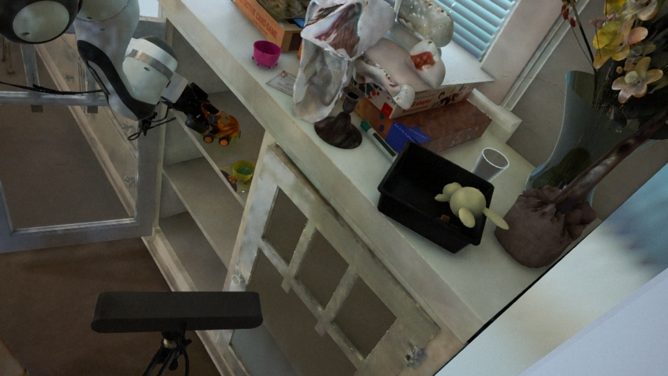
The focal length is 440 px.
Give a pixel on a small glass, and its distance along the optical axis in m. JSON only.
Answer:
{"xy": [482, 168], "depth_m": 0.811}

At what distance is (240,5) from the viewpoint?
1.05 meters

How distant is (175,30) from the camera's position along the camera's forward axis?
1.21m

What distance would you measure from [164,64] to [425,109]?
557 millimetres

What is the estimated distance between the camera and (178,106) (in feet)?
3.61

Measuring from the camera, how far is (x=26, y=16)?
532 millimetres

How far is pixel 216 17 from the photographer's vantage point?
998 millimetres

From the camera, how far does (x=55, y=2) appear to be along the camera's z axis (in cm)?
54.8

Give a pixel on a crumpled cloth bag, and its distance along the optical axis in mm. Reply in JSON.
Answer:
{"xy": [351, 37], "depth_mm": 765}

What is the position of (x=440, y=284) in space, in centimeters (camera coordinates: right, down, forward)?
(15.8, 14.4, 64.9)

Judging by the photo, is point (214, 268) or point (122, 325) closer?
point (122, 325)

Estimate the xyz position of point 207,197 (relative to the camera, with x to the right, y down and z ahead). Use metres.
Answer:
(-0.434, 0.033, 1.502)

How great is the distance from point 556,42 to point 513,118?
0.554 feet

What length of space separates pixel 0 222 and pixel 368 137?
4.106 feet

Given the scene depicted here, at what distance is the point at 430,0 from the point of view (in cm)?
85.0

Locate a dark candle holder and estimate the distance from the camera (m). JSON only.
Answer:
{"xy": [327, 131], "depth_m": 0.796}

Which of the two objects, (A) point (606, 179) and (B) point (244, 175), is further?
(B) point (244, 175)

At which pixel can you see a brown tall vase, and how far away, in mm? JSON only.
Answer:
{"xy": [558, 221], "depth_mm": 661}

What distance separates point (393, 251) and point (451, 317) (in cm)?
13.1

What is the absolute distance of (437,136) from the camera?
0.83 m
